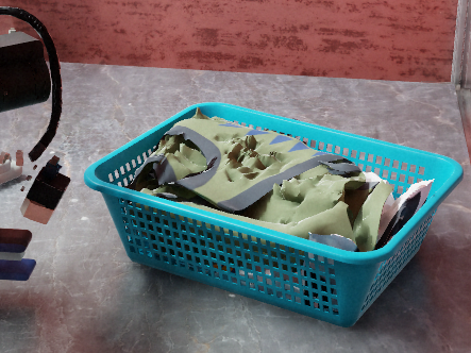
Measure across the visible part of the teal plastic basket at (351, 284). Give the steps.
True size ~ 36.3 cm
Opposite edges: (90, 165), (419, 247)
Size in pixels = sqrt((419 - 90)**2 + (247 - 165)**2) = 339 px
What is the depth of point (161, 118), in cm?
161.3
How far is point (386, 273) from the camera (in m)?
1.17
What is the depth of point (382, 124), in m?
1.63
